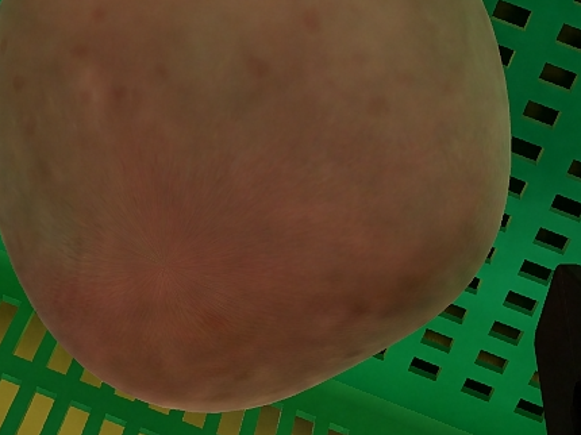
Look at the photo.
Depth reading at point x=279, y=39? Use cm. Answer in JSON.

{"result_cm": 10.1}

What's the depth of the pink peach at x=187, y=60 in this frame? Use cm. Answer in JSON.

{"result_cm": 10.0}

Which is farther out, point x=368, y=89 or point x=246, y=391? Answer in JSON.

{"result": "point x=246, y=391"}

